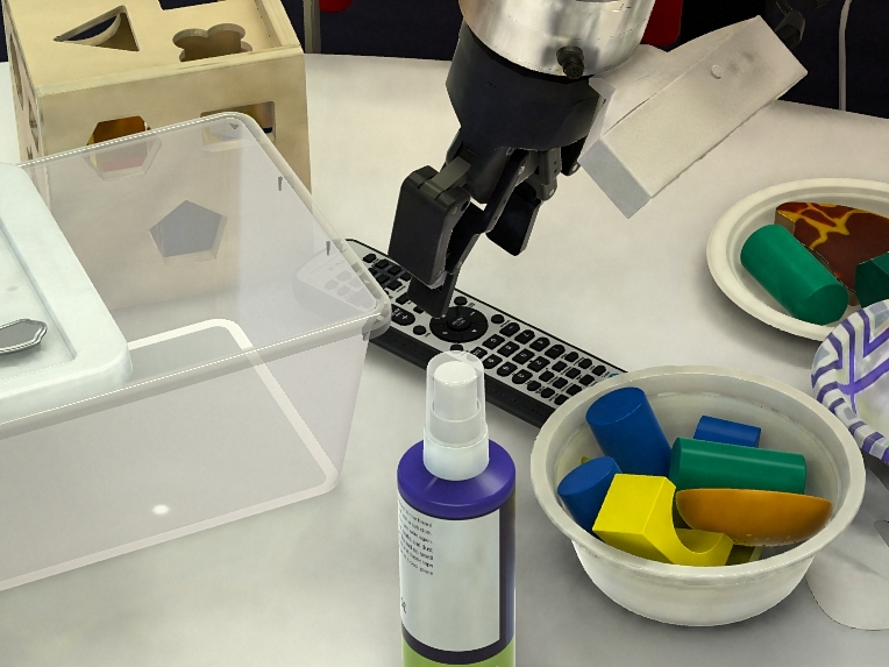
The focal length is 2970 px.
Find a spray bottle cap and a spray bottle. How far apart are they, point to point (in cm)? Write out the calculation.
Spray bottle cap: pixel (460, 406), depth ~ 122.9 cm
Spray bottle: pixel (455, 515), depth ~ 124.7 cm
Gap in the image plane ~ 4.6 cm
Depth gap = 124.7 - 122.9 = 1.8 cm
Distance = sqrt(gap in the image plane**2 + depth gap**2) = sqrt(4.6**2 + 1.8**2) = 4.9 cm
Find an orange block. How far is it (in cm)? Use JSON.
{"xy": [759, 526], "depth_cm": 134.7}
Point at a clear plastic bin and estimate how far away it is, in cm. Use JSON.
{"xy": [11, 504], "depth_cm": 138.0}
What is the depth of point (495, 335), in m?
1.527
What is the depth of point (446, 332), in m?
1.531
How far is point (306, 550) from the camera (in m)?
1.435
